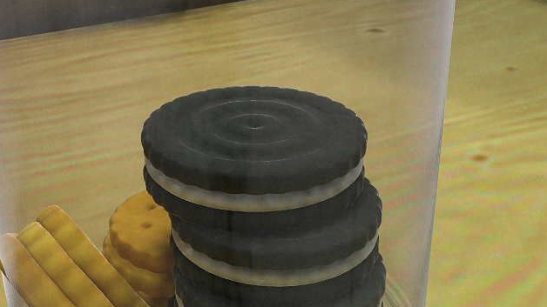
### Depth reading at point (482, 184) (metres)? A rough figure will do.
0.23

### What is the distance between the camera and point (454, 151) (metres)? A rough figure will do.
0.25

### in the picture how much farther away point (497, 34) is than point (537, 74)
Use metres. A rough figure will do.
0.05

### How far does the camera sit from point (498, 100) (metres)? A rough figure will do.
0.29

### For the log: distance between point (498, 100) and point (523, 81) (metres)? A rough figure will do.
0.03

